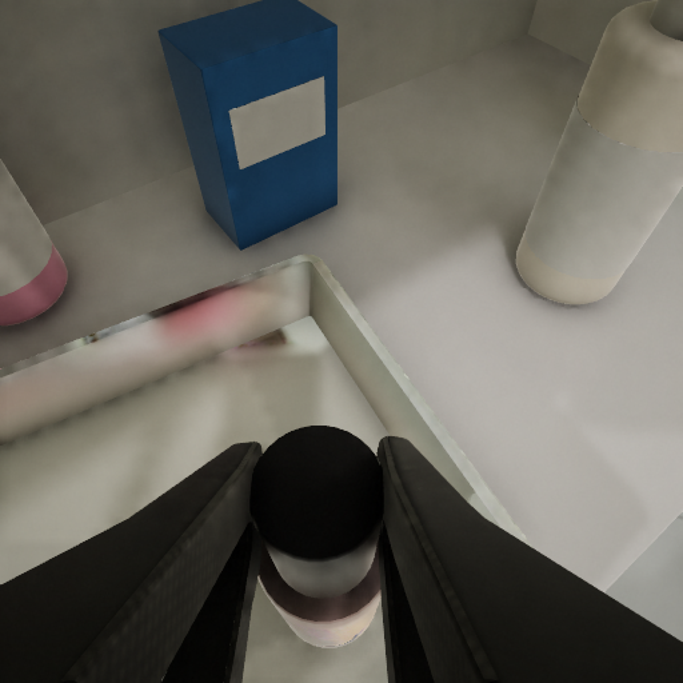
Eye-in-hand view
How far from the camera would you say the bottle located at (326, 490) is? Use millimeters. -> 79 mm
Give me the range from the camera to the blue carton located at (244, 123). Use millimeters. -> 217 mm
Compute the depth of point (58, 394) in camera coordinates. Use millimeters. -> 196 mm
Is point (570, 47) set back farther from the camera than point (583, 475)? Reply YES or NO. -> YES
